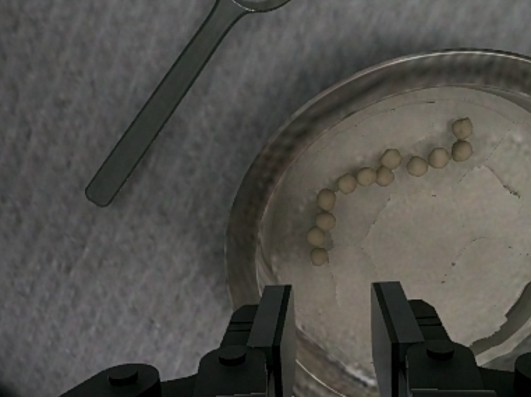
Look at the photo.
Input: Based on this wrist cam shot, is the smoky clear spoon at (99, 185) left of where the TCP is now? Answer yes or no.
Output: Yes
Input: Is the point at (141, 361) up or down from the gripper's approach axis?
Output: Down
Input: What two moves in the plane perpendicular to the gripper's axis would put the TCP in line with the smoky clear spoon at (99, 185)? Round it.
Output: Left: 8 cm, up: 2 cm
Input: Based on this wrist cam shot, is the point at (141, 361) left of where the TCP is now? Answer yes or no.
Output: Yes
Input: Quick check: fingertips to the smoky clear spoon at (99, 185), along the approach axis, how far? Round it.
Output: ~8 cm
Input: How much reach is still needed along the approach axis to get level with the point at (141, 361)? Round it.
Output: ~9 cm
